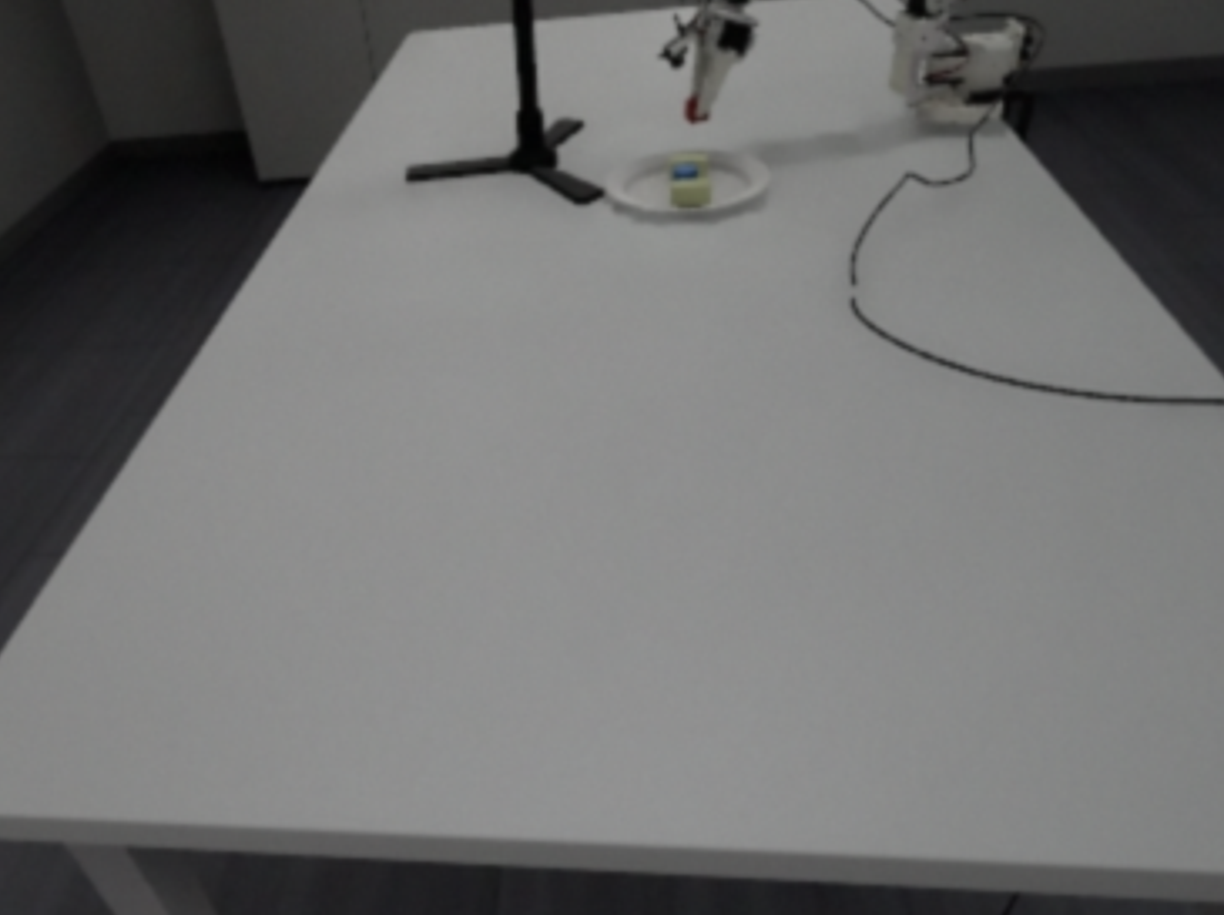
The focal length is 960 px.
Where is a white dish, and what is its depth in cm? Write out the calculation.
Position in the image: (746, 175)
Opposite edges: (603, 182), (770, 182)
Size in the image = 770 − 603 = 167 px
True size ≈ 17.3 cm
Distance from the camera = focal length × true size ÷ size in the image = 960 × 17.3 ÷ 167 = 99.4 cm
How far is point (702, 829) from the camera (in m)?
0.45
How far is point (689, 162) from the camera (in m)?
1.03
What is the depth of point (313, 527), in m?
0.66
